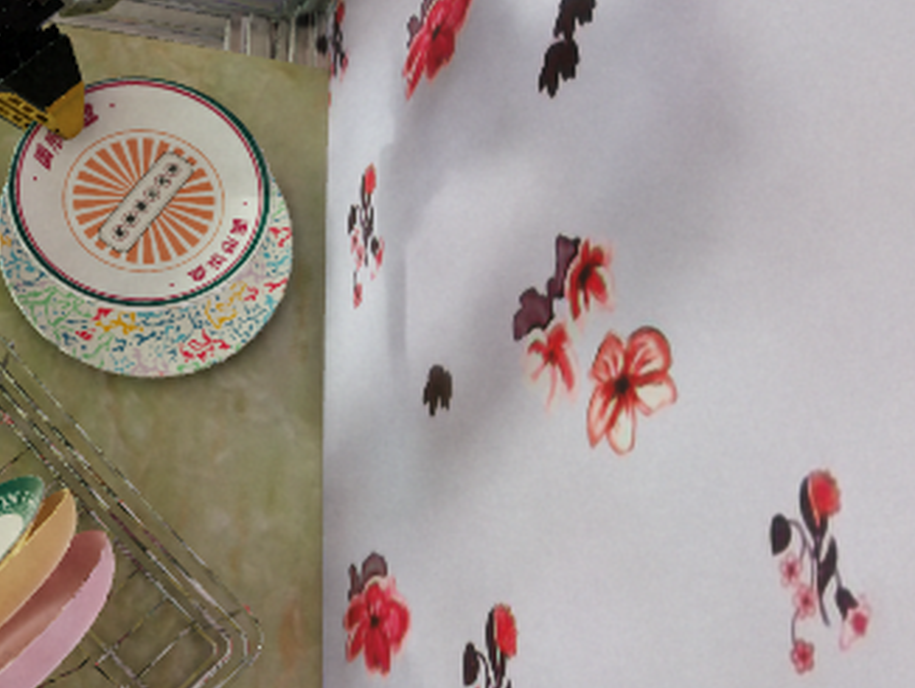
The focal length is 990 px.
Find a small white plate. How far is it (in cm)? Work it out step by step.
Position in the image: (96, 212)
Opposite edges: (9, 193), (272, 193)
Size in pixels = 272 - 9 = 263 px
Real size: about 18.0 cm
Distance = focal length * real size / size in pixels = 990 * 18.0 / 263 = 67.8 cm
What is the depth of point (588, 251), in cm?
47.6
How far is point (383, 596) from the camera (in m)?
0.663
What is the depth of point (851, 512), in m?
0.301
